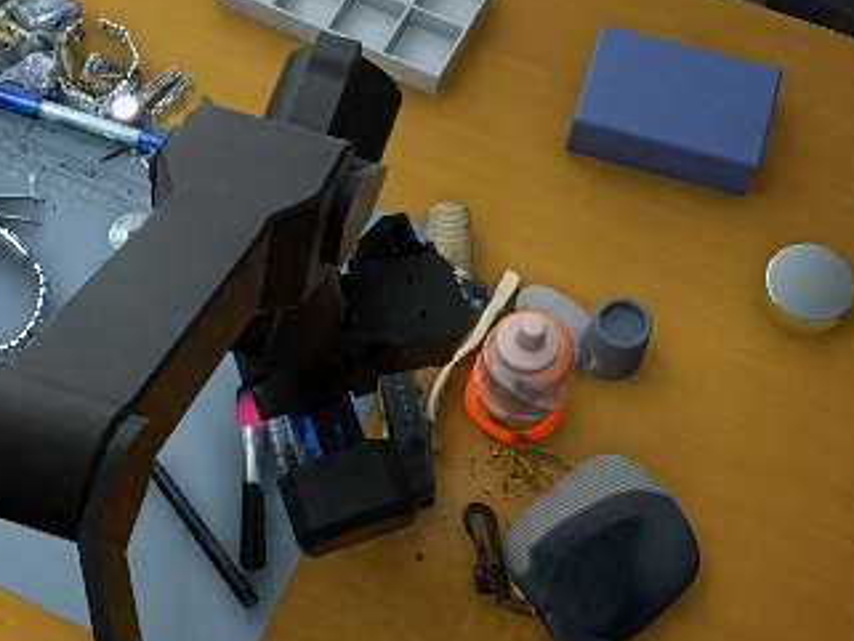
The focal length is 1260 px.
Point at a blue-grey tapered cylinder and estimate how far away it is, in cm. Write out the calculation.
Location: (631, 328)
Edges: (602, 379), (626, 297)
Apparent span = sqrt((626 - 602)^2 + (379 - 297)^2) = 85 px
Actual span ≈ 5.1 cm
Depth = focal length * actual span / apparent span = 1260 * 5.1 / 85 = 75.6 cm
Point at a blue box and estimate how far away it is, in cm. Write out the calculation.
Location: (669, 134)
Edges: (583, 87), (768, 134)
Apparent span = sqrt((768 - 583)^2 + (134 - 87)^2) = 191 px
Actual span ≈ 11.9 cm
Depth = focal length * actual span / apparent span = 1260 * 11.9 / 191 = 78.5 cm
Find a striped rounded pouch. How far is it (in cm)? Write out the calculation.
Location: (637, 538)
Edges: (542, 626), (671, 497)
Apparent span = sqrt((671 - 542)^2 + (626 - 497)^2) = 182 px
Actual span ≈ 10.3 cm
Depth = focal length * actual span / apparent span = 1260 * 10.3 / 182 = 71.3 cm
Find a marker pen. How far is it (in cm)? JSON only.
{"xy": [41, 110], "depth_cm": 83.3}
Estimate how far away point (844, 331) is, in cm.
78.5
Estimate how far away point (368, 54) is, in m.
0.846
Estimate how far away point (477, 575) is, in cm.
72.6
